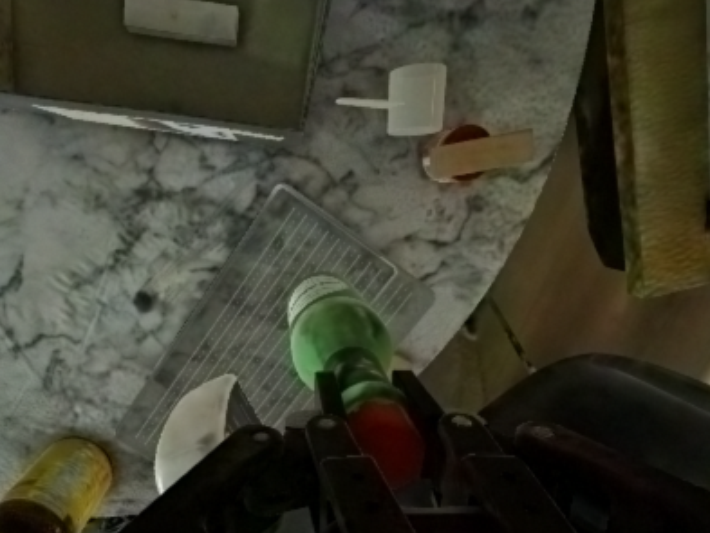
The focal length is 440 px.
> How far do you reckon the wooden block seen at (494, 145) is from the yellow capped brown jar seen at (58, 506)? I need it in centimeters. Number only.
48.3
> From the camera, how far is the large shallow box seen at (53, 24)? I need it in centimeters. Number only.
37.4
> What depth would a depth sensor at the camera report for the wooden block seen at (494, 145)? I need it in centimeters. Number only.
38.8
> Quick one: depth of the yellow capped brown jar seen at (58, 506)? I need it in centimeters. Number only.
32.9
